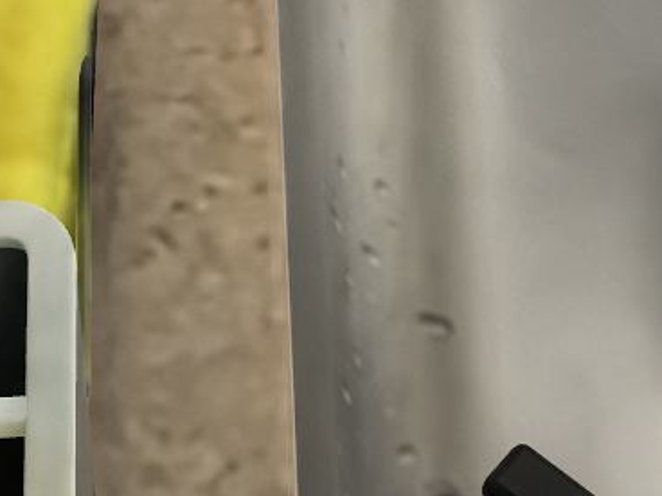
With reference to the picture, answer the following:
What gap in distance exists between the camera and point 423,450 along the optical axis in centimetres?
72.3

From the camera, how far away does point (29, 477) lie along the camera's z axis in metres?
0.48

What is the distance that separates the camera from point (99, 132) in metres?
0.61

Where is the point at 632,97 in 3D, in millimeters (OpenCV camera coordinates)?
(79, -40, 794)

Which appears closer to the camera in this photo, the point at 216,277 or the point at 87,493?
the point at 87,493

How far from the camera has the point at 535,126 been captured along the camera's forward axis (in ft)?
2.58

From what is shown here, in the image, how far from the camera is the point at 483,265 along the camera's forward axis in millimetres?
761

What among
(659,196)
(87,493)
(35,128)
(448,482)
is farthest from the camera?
(659,196)

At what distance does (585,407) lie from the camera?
0.74 m

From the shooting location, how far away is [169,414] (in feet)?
1.89

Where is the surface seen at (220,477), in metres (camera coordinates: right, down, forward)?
(-0.021, 0.043, 0.569)

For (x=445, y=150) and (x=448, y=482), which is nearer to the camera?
(x=448, y=482)

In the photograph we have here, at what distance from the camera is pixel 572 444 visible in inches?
28.89

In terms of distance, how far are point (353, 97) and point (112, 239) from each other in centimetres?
17.8

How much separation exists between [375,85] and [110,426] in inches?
8.76

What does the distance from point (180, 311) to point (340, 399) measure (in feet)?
0.38

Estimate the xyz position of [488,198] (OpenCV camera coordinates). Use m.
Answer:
(0.040, -0.013, 0.773)

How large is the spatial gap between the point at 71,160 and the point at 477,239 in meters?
0.20

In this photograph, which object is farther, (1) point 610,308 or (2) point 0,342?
(1) point 610,308

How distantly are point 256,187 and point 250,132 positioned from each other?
14mm

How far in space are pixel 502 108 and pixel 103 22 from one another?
0.18 m

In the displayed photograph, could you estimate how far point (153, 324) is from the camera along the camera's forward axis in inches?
23.16

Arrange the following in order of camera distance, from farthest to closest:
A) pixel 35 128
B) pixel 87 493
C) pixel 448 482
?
pixel 448 482 > pixel 35 128 > pixel 87 493
